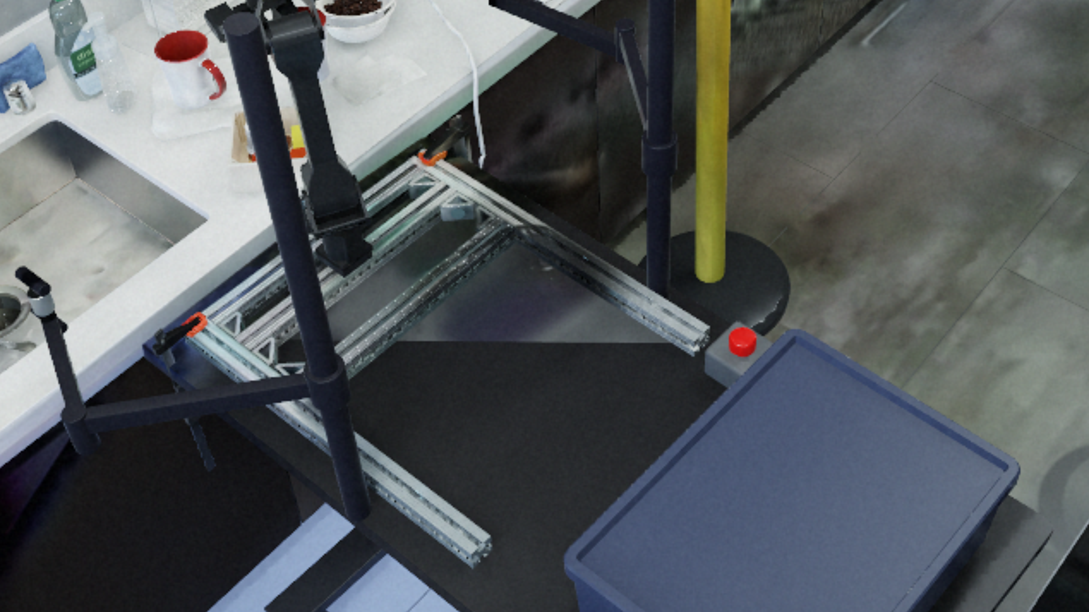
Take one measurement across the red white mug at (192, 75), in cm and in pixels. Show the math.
Actual size ≈ 13.0 cm
Edge pixels: (173, 32), (206, 104)
Apparent size = √((206 - 173)² + (104 - 32)²) = 79 px
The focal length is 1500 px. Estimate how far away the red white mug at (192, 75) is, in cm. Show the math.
Distance = focal length · actual size / apparent size = 1500 · 13.0 / 79 = 246.8 cm
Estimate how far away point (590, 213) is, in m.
3.238
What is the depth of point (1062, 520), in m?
2.972
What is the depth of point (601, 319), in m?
2.272
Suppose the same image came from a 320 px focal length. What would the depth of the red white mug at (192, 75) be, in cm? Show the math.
Distance = focal length · actual size / apparent size = 320 · 13.0 / 79 = 52.7 cm
